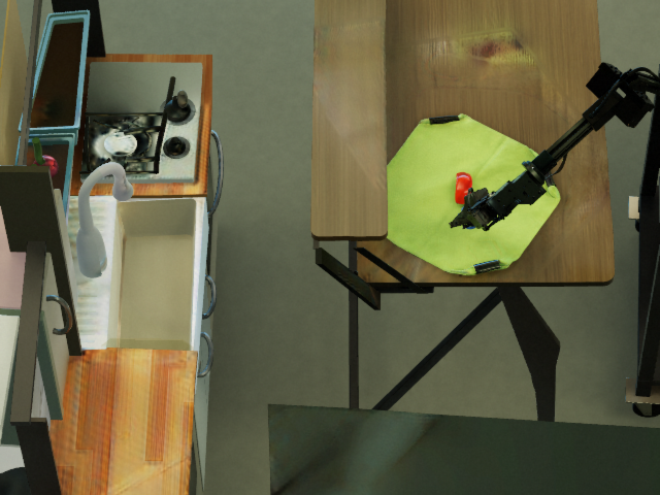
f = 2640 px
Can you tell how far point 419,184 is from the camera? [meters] around 4.52 m
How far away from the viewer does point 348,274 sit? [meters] around 4.37 m
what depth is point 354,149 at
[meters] around 4.41 m
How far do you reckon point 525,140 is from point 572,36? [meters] around 0.24 m
